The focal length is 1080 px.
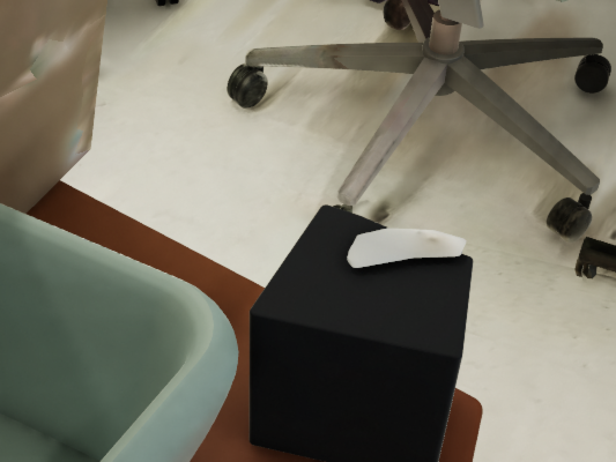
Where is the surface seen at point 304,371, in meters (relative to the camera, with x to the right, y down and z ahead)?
(-0.002, 0.088, 0.673)

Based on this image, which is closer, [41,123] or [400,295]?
[400,295]

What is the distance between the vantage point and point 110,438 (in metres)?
0.710

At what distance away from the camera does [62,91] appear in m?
0.840

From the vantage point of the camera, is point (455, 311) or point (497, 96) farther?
point (497, 96)

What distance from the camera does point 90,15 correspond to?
814 millimetres

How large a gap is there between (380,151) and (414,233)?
1033 mm

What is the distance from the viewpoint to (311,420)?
70.8 cm

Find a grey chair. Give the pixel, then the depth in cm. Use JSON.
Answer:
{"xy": [438, 57], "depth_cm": 181.1}

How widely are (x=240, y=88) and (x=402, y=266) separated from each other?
4.234 ft

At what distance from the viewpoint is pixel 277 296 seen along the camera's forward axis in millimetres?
657

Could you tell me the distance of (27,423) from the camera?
73.6cm

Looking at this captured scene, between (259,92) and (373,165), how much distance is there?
349 mm

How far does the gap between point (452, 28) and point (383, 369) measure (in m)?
1.217

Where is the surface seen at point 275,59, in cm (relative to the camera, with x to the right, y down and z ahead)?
(-5.7, -30.3, 190.3)

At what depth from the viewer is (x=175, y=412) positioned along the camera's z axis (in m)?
0.575

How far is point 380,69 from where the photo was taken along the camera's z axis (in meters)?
1.869

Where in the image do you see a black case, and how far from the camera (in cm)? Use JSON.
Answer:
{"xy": [372, 337], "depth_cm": 63.7}

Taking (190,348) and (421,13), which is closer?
(190,348)
